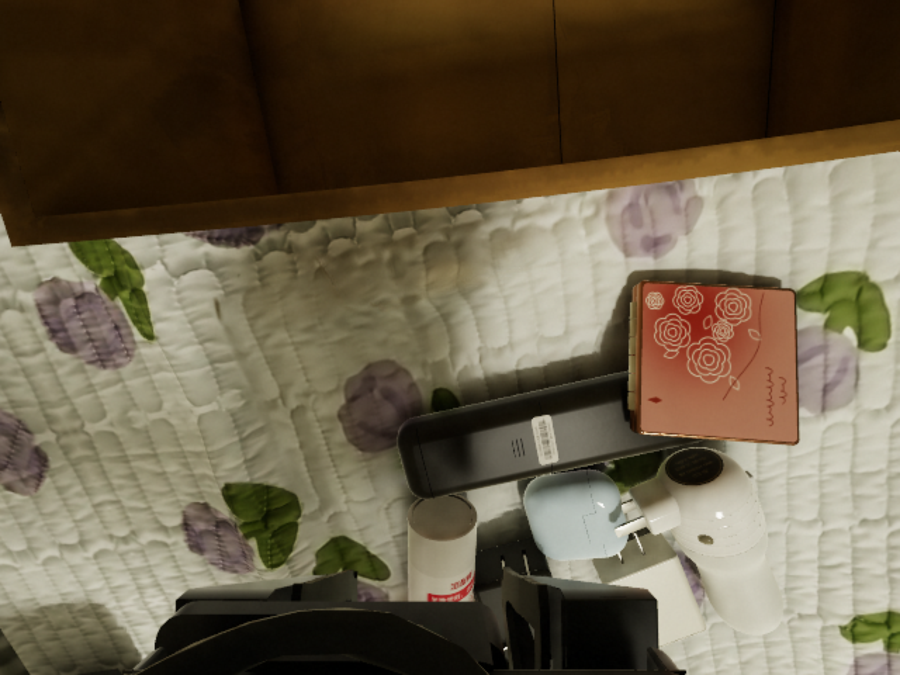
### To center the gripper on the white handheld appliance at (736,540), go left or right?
right

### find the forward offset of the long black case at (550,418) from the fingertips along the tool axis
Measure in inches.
1.4 in

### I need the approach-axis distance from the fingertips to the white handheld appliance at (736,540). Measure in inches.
1.4 in

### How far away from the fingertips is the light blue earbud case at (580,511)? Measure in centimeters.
9.6 cm

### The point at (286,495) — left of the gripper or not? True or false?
true

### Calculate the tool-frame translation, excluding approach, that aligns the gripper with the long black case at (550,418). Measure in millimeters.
right by 55 mm; up by 61 mm

